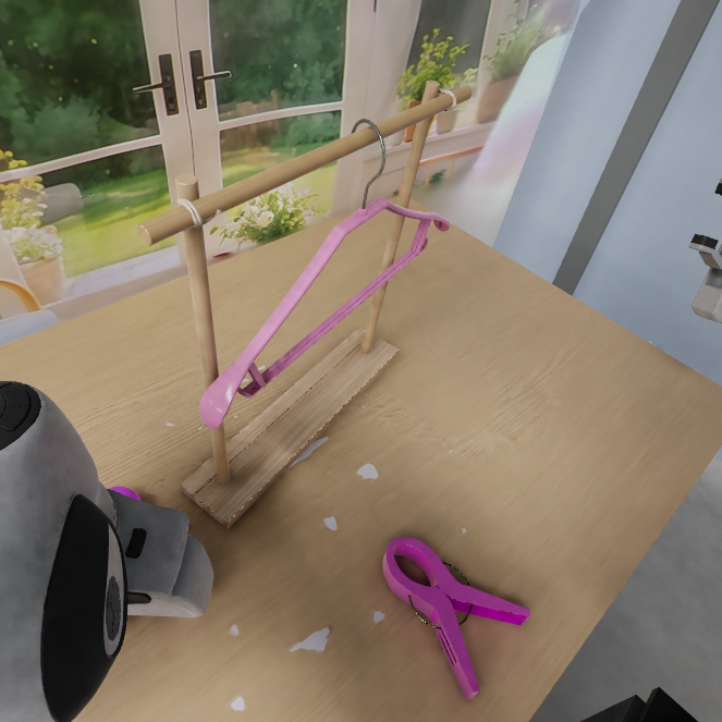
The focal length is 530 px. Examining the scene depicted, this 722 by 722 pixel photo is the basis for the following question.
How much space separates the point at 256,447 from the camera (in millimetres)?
619

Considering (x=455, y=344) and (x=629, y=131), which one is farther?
(x=629, y=131)

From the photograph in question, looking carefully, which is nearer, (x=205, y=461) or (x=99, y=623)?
(x=99, y=623)

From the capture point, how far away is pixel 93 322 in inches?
29.39

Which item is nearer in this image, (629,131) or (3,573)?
(3,573)

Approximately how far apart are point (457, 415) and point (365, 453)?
14.0 cm

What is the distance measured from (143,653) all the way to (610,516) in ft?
1.68

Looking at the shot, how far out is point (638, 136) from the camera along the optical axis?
1.33m

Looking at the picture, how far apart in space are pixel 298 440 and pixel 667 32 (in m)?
1.29

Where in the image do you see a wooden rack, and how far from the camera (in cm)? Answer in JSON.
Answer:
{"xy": [237, 465], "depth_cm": 60.0}

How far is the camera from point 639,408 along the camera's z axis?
0.74 metres

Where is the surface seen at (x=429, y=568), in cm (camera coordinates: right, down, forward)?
(7.0, 21.1, 53.7)

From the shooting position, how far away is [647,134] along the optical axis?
4.323 ft

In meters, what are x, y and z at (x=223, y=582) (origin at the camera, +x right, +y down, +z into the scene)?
(-0.135, 0.218, 0.527)

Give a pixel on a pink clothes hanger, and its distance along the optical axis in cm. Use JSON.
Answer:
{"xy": [217, 408], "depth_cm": 43.5}

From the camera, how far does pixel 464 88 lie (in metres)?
0.51

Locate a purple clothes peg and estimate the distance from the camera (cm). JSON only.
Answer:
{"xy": [453, 645], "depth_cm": 48.0}

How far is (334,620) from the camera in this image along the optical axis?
513 millimetres

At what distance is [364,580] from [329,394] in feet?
0.77

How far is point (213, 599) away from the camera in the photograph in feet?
1.69
